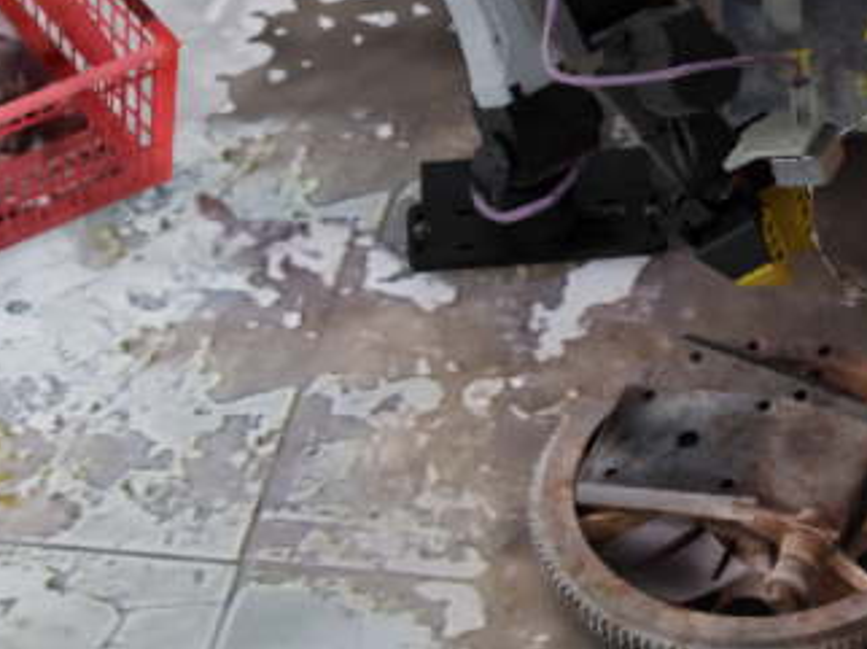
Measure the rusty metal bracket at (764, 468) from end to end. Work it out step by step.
Actual span ≈ 19.9 cm
Opposite edges: (600, 434), (861, 489)
Apparent span = √((861 - 600)² + (489 - 434)²) = 267 px
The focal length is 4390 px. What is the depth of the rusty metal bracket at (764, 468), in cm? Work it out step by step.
Distance = focal length · actual span / apparent span = 4390 · 19.9 / 267 = 327.2 cm
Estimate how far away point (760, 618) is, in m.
3.001
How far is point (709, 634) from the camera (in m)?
2.991
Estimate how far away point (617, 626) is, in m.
3.017
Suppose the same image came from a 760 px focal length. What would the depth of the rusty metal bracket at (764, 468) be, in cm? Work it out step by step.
Distance = focal length · actual span / apparent span = 760 · 19.9 / 267 = 56.6 cm
